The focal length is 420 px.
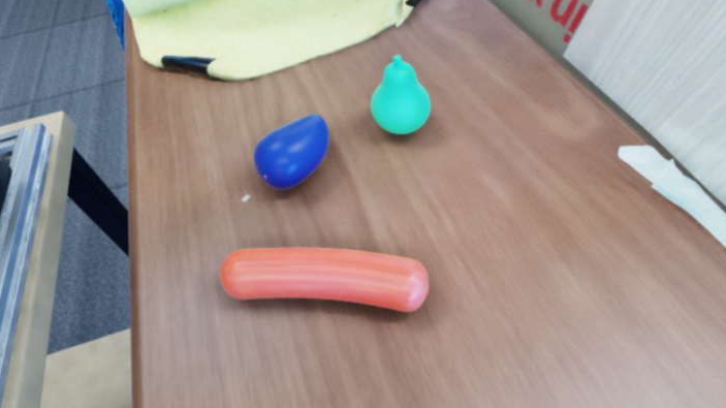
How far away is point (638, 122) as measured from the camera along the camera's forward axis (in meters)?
0.30

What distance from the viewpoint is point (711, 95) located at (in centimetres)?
25.6

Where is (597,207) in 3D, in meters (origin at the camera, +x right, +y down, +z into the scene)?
(0.140, 0.001, 0.265)

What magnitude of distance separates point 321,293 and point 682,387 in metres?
0.17

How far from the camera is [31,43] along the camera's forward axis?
1570mm

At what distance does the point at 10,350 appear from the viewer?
10.36 inches

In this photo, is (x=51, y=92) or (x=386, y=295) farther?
(x=51, y=92)

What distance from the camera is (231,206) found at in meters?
0.28

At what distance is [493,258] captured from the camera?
0.25 metres

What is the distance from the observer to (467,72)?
0.34m

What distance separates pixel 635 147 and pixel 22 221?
43.8 centimetres

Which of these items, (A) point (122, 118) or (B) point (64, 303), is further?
(A) point (122, 118)

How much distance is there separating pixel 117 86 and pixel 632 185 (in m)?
1.56

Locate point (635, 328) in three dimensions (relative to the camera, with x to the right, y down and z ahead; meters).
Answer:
(0.135, 0.061, 0.224)

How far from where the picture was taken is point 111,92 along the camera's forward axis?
1.37 meters

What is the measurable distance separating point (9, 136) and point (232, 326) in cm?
30.4

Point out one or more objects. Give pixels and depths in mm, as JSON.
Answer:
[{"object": "green toy pear", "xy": [397, 93], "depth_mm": 274}, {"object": "red toy sausage", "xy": [328, 268], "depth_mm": 219}]

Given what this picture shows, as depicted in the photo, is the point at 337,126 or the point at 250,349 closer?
the point at 250,349
